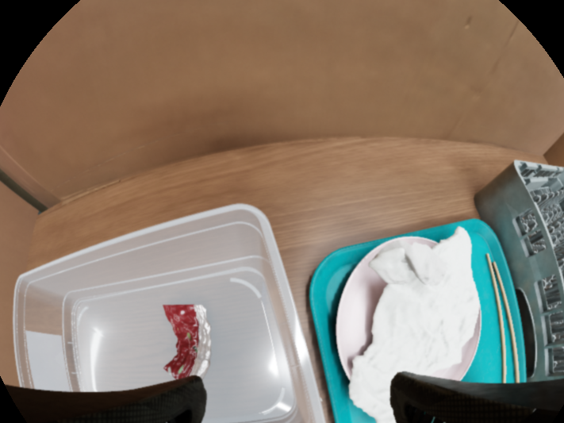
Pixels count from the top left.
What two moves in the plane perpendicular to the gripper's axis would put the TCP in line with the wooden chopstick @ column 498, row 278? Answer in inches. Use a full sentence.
Aiming the tool tip at the wooden chopstick @ column 498, row 278 without moving forward requires 11.9 inches to the right and 0.0 inches up.
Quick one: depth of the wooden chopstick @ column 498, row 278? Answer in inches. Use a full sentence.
In this image, the depth of the wooden chopstick @ column 498, row 278 is roughly 8.4 inches.
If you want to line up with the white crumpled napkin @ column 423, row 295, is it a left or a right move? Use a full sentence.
To grasp the white crumpled napkin @ column 423, row 295, the jaws have to slide right.
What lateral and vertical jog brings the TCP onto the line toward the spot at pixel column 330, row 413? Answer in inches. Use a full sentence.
The sideways and vertical offset from the gripper's axis to the spot at pixel column 330, row 413 is 1.6 inches to the right and 4.7 inches down.
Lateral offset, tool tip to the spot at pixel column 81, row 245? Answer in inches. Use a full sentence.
The TCP must translate sideways to align with the spot at pixel column 81, row 245, by 12.9 inches to the left.
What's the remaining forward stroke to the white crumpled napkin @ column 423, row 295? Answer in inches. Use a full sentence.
The approach-axis offset between the TCP and the white crumpled napkin @ column 423, row 295 is 3.9 inches.
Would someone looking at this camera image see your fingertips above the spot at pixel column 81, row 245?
No.
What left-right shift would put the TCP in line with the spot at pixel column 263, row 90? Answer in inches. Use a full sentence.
Relative to the jaws, the side-to-side position of the spot at pixel column 263, row 90 is 1.2 inches to the left.
